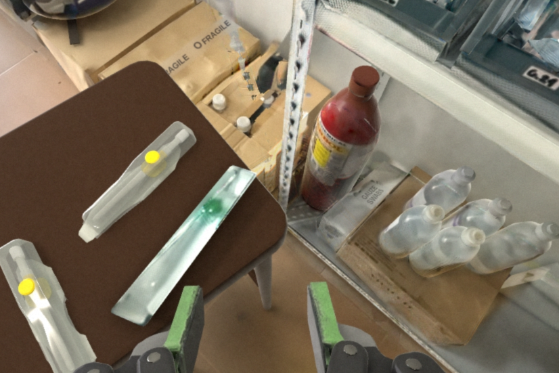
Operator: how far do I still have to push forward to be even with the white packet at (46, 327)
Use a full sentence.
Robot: Measured along the approach axis, the fingertips are short of the white packet at (46, 327) by 0.055 metres.
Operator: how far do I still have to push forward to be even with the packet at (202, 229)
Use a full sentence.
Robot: Measured along the approach axis, the fingertips are short of the packet at (202, 229) by 0.093 metres.
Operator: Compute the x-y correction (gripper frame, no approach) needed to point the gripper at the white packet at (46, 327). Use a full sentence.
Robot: The in-plane displacement from the gripper axis to the white packet at (46, 327) amounts to 0.152 metres left and 0.067 metres down.
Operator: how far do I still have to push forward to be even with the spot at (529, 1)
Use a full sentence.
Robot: Measured along the approach axis, the fingertips are short of the spot at (529, 1) by 0.185 metres.
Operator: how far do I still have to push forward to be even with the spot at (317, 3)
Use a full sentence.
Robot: Measured along the approach axis, the fingertips are short of the spot at (317, 3) by 0.267 metres.
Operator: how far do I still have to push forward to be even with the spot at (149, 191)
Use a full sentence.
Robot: Measured along the approach axis, the fingertips are short of the spot at (149, 191) by 0.139 metres.
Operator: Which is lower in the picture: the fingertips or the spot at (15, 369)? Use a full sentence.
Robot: The spot at (15, 369) is lower in the picture.
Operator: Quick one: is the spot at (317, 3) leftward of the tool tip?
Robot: No.
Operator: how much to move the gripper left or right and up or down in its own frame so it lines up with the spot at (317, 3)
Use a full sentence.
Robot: The in-plane displacement from the gripper axis to the spot at (317, 3) amounts to 0.060 metres right and 0.161 metres up.
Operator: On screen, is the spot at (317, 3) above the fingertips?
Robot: Yes.
